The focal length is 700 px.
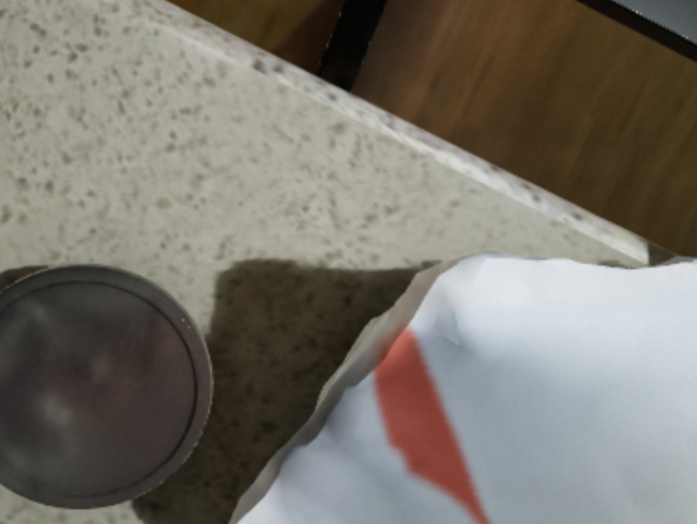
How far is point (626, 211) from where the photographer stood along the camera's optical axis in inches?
51.13

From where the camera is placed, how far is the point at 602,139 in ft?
4.18

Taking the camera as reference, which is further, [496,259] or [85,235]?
[85,235]

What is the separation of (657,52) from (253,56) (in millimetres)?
1146

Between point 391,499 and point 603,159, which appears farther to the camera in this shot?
point 603,159

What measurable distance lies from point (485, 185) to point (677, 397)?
14.8cm

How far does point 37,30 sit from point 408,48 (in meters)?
0.95

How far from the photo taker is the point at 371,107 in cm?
35.5

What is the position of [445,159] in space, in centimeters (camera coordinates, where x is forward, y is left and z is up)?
(35.8, -4.9, 5.2)

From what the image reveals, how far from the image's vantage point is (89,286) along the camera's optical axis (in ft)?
0.94

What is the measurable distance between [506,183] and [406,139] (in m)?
0.06

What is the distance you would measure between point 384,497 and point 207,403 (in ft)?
0.29

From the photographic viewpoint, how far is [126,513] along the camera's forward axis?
13.89 inches

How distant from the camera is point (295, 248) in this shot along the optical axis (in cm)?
35.1

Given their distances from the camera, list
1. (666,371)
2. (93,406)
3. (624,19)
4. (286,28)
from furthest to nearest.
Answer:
(286,28)
(624,19)
(93,406)
(666,371)

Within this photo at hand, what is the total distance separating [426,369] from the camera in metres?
0.24

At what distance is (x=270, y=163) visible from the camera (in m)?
0.34

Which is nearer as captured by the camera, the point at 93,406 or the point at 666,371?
the point at 666,371

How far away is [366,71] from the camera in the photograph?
1.20m

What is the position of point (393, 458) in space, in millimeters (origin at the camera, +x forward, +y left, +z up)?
(247, -16, -69)

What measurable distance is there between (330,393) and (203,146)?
0.484 ft

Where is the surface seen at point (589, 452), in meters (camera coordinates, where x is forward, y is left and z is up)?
(0.249, -0.085, -0.068)

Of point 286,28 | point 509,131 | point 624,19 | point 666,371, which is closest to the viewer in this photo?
point 666,371
